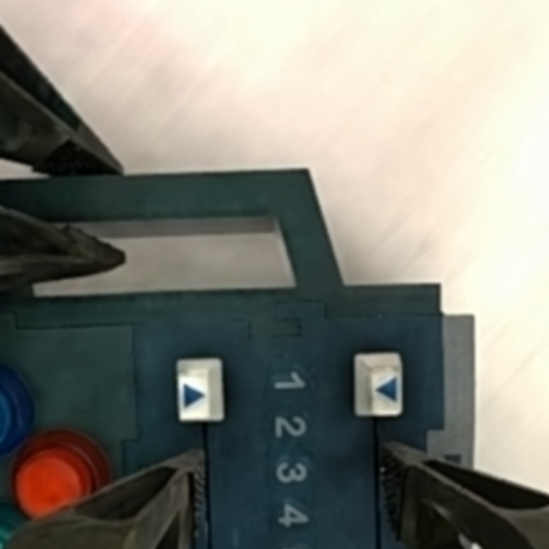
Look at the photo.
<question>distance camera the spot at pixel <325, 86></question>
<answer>About 25.6 centimetres.</answer>
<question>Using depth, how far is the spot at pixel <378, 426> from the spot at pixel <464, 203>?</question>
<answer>About 14.2 centimetres.</answer>
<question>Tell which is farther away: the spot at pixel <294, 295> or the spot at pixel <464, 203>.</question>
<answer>The spot at pixel <464, 203>.</answer>
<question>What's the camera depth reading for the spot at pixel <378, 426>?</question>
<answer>About 15.0 centimetres.</answer>
